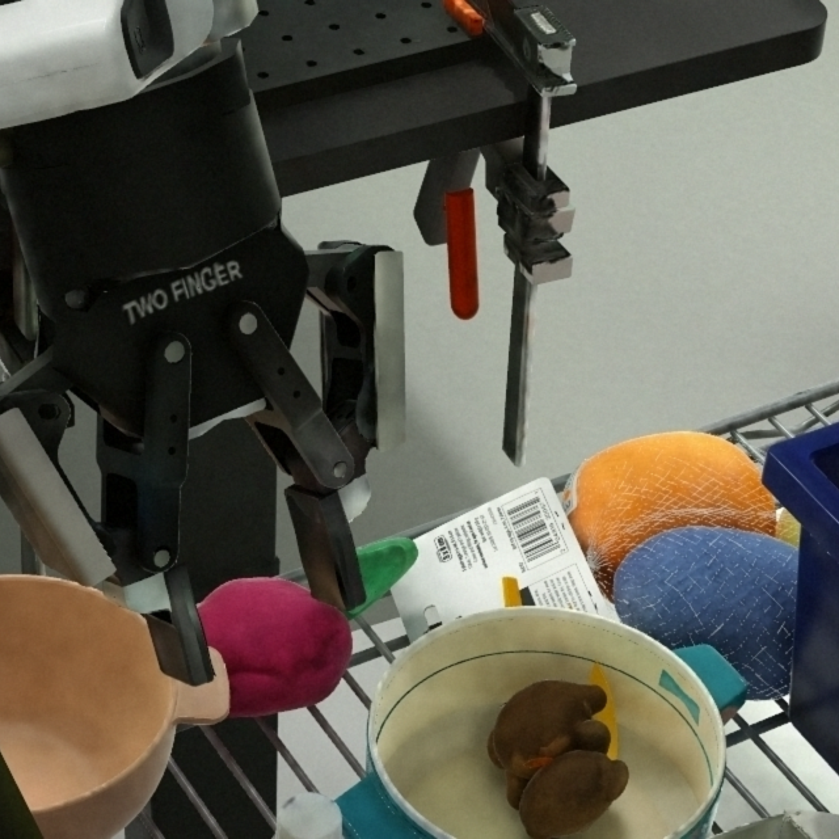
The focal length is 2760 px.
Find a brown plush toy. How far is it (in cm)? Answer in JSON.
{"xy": [581, 776], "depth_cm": 97.4}
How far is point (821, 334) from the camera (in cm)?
246.4
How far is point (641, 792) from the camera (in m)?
1.012
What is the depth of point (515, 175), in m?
1.322
